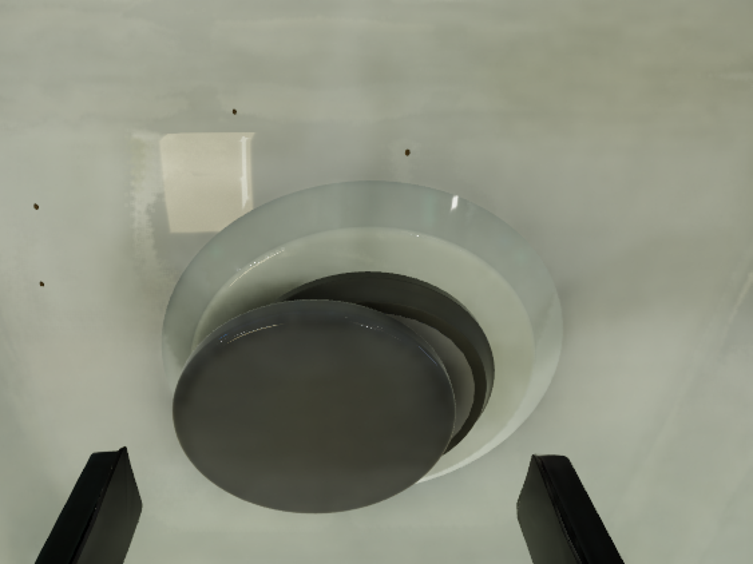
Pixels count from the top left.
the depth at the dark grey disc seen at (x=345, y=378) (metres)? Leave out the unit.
0.113
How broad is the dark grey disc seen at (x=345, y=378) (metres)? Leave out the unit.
0.069
